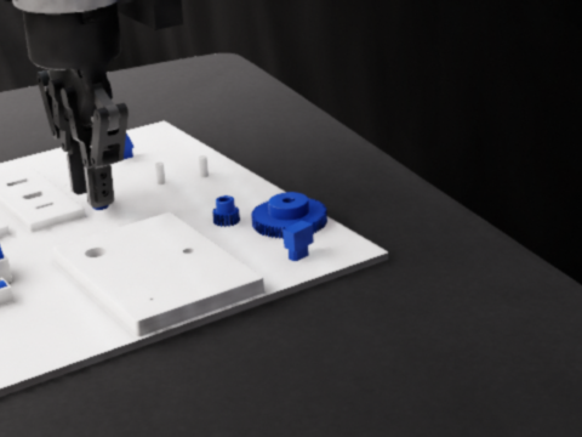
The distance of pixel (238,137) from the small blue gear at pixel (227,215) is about nine inches.
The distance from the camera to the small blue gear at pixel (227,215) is forty-one inches.
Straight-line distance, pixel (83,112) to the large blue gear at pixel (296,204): seven inches.
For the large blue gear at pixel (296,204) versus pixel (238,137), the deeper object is pixel (238,137).
